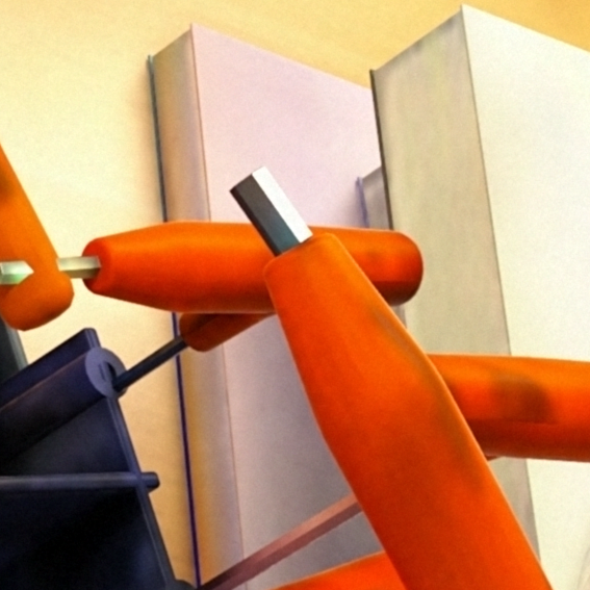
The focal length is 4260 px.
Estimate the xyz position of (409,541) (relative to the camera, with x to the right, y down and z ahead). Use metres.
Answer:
(0.015, 0.031, 0.539)

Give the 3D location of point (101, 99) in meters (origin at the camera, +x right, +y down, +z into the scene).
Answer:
(-0.038, -0.038, 0.826)

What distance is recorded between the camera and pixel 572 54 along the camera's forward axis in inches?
31.69

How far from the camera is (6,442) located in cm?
69.8

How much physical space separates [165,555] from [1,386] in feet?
0.149

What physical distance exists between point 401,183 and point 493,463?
0.066 meters

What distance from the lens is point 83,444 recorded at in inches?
27.11

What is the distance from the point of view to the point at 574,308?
77.0cm

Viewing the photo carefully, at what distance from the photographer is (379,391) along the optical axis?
0.538 m

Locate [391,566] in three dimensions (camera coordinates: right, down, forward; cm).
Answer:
(1.3, 3.6, 56.2)

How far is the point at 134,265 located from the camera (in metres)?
0.632

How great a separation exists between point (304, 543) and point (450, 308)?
4.77 inches

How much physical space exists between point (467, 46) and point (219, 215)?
0.202 ft

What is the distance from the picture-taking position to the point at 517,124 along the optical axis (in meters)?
0.784

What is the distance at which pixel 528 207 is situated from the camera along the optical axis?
30.49 inches

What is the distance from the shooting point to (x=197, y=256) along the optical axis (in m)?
0.638

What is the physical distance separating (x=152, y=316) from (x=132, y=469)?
0.424ft

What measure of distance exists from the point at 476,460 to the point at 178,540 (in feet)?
0.819
